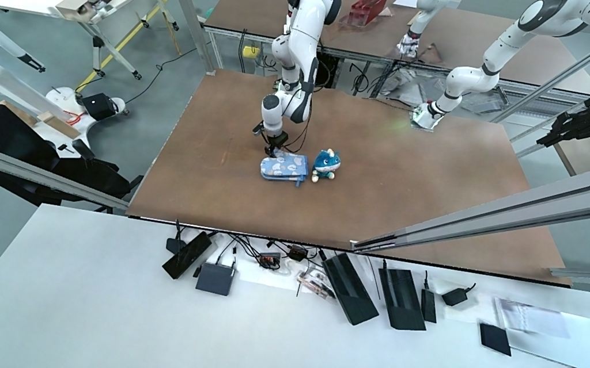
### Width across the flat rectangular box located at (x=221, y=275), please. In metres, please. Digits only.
0.152

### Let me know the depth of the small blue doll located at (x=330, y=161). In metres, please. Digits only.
0.912

